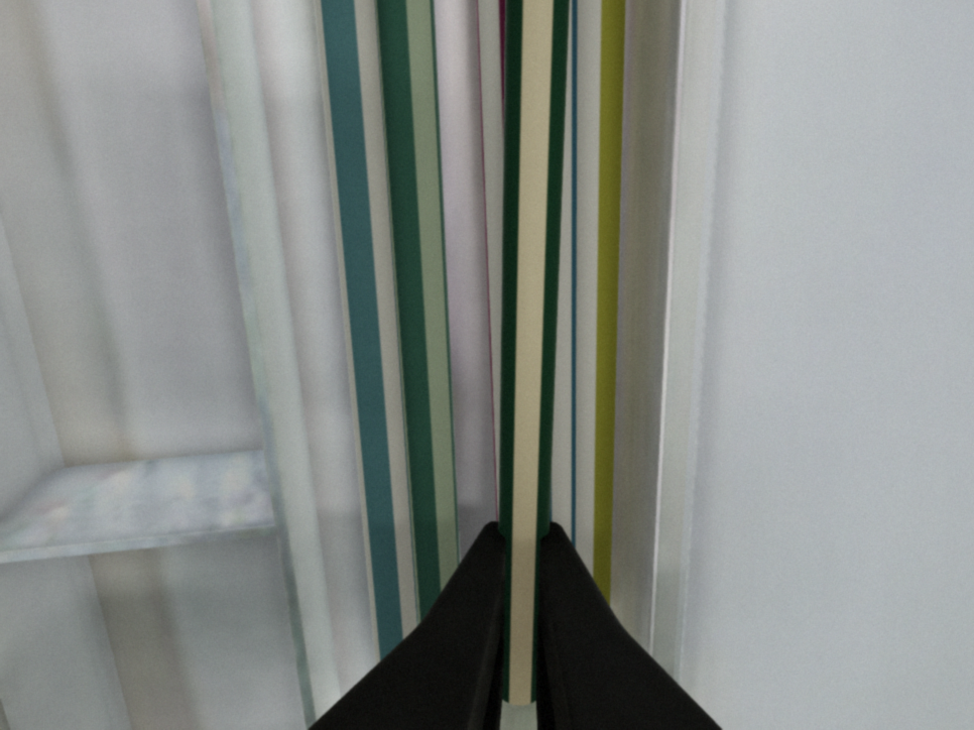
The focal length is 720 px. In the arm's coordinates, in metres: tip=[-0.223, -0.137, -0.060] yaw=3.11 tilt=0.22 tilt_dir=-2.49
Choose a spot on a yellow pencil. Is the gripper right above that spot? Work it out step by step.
Yellow pencil: pixel (602, 152)
Going straight down, the gripper lands at: (518, 534)
Error right in the picture: about 0.009 m
Error up in the picture: about 0.062 m
Picture right, in the arm's axes = (cos(yaw), sin(yaw)) = (cos(3.11), sin(3.11)) = (-1.000, 0.032)
Picture up, in the arm's axes = (-sin(yaw), cos(yaw)) = (-0.032, -1.000)
Move = error right * picture right + error up * picture up = 0.009 * (-1.000, 0.032) + 0.062 * (-0.032, -1.000) = (-0.011, -0.062) m
Goal = tip + move = (-0.223, -0.137) + (-0.011, -0.062) = (-0.234, -0.199) m
Length of the move = sqrt((-0.011)^2 + (-0.062)^2) = 0.063 m
Lined up (within 0.02 m)? 0.063 >= 0.02, so no
